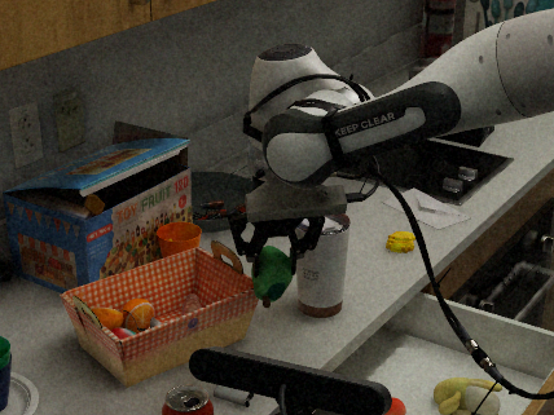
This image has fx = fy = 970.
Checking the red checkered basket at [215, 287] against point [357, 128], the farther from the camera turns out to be the red checkered basket at [215, 287].
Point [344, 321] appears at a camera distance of 1.59 meters.
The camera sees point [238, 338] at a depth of 1.53 meters.
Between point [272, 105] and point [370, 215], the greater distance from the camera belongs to point [370, 215].
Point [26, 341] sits 1.53 meters from the camera.
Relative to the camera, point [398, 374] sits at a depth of 1.74 meters.
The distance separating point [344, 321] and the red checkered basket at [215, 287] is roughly 0.22 meters.
